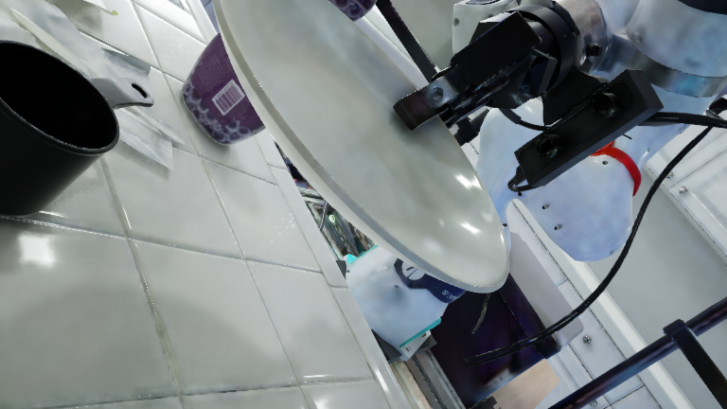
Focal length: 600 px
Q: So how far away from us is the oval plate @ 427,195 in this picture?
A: It's about 36.6 cm away.
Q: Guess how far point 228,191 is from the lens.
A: Roughly 53.1 cm.
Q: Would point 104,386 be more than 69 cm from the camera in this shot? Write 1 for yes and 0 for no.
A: 0
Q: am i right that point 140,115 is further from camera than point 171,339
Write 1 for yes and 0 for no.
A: 1
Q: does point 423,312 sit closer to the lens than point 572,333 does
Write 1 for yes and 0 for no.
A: 1
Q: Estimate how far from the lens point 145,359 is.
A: It's 33.2 cm away.
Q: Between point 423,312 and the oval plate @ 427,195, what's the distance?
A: Approximately 52.8 cm.
